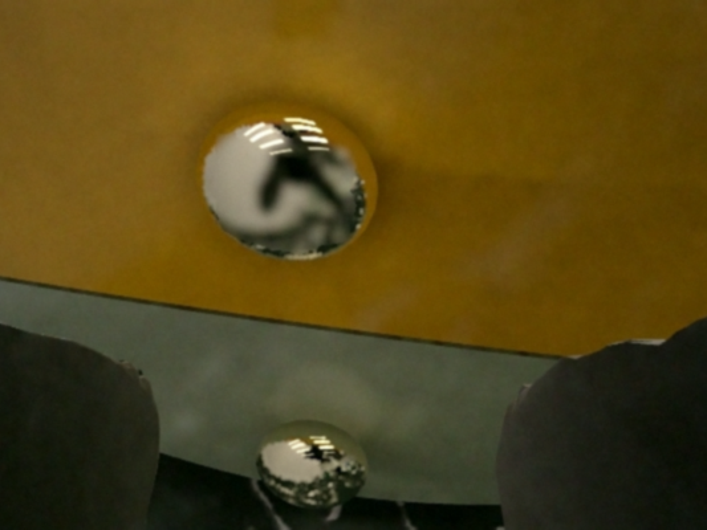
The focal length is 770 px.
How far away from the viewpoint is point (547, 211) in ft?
0.34

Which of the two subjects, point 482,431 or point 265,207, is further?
point 482,431

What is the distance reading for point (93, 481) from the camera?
6.7 cm

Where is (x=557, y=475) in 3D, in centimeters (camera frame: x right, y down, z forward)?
(1.6, 1.6, 5.9)

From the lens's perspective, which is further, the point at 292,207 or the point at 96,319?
the point at 96,319

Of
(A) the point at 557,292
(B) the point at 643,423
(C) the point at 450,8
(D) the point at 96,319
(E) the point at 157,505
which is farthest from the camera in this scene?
(E) the point at 157,505

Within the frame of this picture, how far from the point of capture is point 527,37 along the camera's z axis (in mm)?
85

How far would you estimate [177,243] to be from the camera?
0.12 metres

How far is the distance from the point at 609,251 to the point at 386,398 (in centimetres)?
5.6

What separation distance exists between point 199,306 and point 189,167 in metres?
0.03

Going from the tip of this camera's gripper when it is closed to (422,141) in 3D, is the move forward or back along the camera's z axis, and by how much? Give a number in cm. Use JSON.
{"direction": "forward", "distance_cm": 2.0}

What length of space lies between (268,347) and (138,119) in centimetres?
5.1

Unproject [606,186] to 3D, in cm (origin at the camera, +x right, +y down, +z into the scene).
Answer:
(3.3, -1.0, 9.9)

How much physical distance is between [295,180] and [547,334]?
0.06 meters

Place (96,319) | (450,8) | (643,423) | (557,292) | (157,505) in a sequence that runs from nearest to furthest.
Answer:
(643,423), (450,8), (557,292), (96,319), (157,505)

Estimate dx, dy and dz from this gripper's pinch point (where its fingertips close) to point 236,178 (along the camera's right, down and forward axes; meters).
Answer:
(-0.011, -0.020, 0.012)

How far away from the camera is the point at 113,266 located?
0.425ft

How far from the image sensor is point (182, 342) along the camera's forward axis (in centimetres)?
14.4

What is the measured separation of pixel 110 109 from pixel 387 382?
0.226 ft

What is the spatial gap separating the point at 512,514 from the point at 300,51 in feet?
0.19

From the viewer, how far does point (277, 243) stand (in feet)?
0.31

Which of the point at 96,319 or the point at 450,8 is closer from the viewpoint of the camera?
the point at 450,8

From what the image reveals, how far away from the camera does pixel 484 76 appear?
0.294 feet

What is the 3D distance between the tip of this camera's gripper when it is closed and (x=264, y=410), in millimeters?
84

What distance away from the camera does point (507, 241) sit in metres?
0.11

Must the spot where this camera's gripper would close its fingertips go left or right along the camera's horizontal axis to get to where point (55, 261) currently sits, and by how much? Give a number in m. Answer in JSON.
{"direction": "left", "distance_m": 0.048}

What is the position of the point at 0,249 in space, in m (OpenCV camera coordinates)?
(-0.060, -0.003, 0.132)
